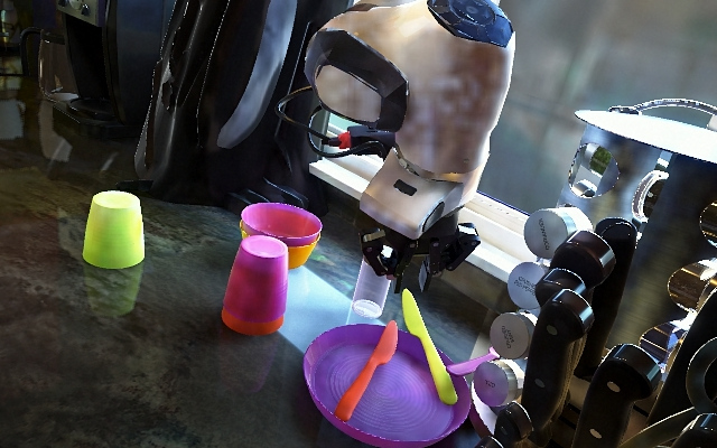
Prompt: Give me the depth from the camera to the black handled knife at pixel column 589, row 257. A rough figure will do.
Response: around 23 cm

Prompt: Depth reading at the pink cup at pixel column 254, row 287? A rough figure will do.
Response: around 61 cm

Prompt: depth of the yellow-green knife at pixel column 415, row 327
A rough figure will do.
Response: around 67 cm

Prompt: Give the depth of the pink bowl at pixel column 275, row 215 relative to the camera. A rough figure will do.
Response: around 84 cm

